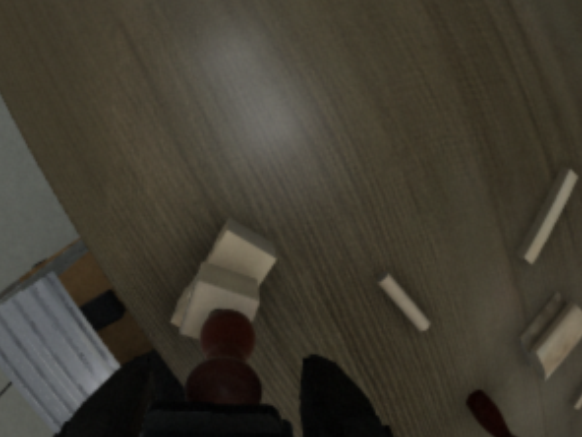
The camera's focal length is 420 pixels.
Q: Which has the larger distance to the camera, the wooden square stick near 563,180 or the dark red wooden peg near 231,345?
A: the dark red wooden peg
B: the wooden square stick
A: B
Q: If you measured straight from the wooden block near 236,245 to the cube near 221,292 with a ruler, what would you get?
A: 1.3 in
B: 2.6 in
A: A
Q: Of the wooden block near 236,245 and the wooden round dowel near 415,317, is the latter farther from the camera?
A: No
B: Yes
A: B
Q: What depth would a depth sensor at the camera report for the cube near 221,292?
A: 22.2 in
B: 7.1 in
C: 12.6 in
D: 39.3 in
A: B
